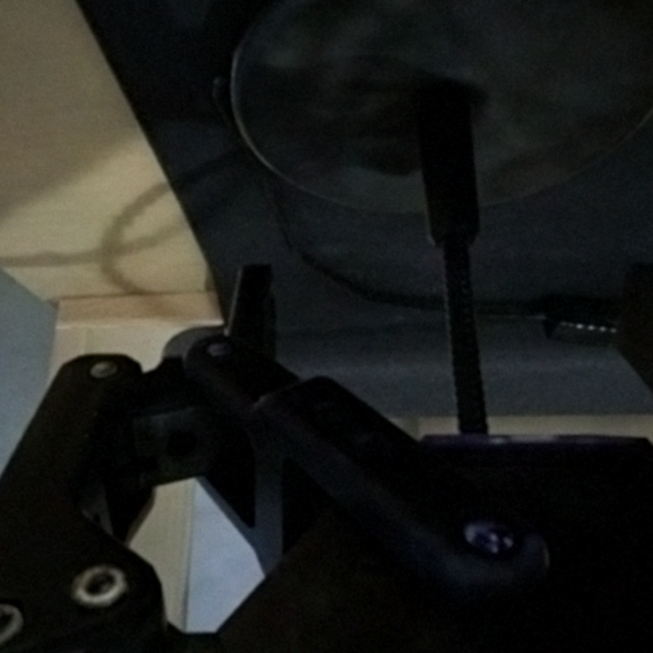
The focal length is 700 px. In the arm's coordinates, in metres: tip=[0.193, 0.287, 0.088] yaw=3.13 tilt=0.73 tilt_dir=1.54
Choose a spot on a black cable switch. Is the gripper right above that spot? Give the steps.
Black cable switch: pixel (600, 329)
Going straight down, the gripper lands at: (421, 97)
Gap right in the picture ≈ 0.105 m
Gap up in the picture ≈ -0.159 m
Picture right, in the arm's axes = (cos(yaw), sin(yaw)) = (cos(3.13), sin(3.13)) = (-1.000, 0.012)
Picture up, in the arm's axes = (-sin(yaw), cos(yaw)) = (-0.012, -1.000)
Move = gap right · picture right + gap up · picture up = 0.105 · (-1.000, 0.012) + (-0.159) · (-0.012, -1.000) = (-0.103, 0.160) m
New position = tip + move = (0.193, 0.287) + (-0.103, 0.160) = (0.090, 0.447) m
Distance to move = √((-0.103)² + 0.160²) = 0.190 m
Lined up (within 0.02 m)? 0.190 ≥ 0.02, so no
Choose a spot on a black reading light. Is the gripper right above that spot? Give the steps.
Black reading light: pixel (452, 3)
Going straight down, the gripper lands at: (421, 97)
Gap right in the picture ≈ 0.003 m
Gap up in the picture ≈ 0.034 m
Picture right, in the arm's axes = (cos(yaw), sin(yaw)) = (cos(3.13), sin(3.13)) = (-1.000, 0.012)
Picture up, in the arm's axes = (-sin(yaw), cos(yaw)) = (-0.012, -1.000)
Move = gap right · picture right + gap up · picture up = 0.003 · (-1.000, 0.012) + 0.034 · (-0.012, -1.000) = (-0.003, -0.034) m
New position = tip + move = (0.193, 0.287) + (-0.003, -0.034) = (0.190, 0.253) m
Distance to move = √((-0.003)² + (-0.034)²) = 0.034 m
Lined up (within 0.02 m)? 0.034 ≥ 0.02, so no
